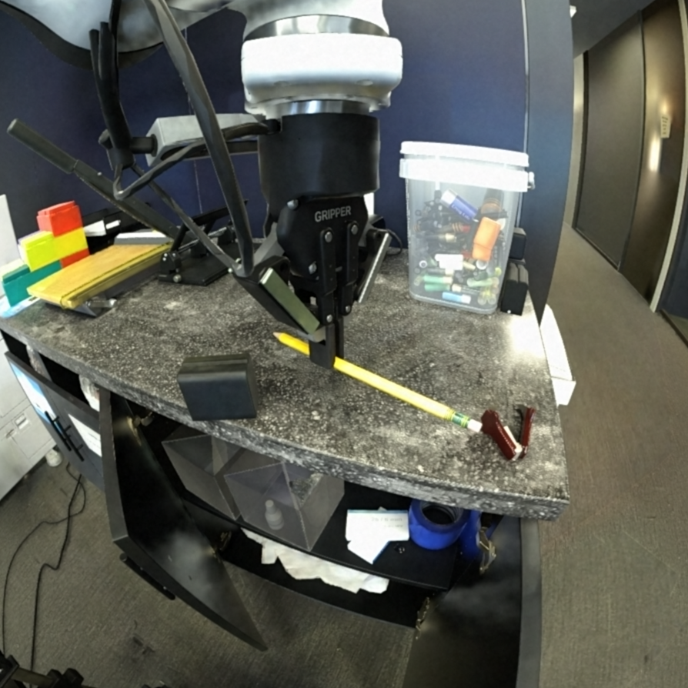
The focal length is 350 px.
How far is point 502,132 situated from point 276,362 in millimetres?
643

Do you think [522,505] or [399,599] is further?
[399,599]

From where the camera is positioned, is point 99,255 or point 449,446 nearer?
point 449,446

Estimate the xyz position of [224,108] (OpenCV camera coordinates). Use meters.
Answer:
(-0.317, -0.628, 0.745)

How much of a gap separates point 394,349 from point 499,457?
0.20m

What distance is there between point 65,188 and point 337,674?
2082mm

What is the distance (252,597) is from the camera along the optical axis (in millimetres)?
838

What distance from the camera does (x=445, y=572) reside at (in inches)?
20.22

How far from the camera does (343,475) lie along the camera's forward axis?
312 millimetres

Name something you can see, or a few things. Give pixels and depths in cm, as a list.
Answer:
- yellow pencil (415, 399): 22.3 cm
- yellow paper cutter (85, 275): 61.4 cm

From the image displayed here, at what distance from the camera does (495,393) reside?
0.36m

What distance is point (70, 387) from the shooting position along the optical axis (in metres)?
0.72

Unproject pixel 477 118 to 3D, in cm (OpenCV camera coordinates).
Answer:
(28.2, -46.9, 58.7)

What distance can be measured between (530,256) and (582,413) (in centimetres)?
118.6

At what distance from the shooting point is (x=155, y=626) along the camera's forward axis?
702 millimetres

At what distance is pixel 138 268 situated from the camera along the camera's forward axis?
0.64m

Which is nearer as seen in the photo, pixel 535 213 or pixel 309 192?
pixel 309 192

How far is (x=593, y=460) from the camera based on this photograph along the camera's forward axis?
118.9cm
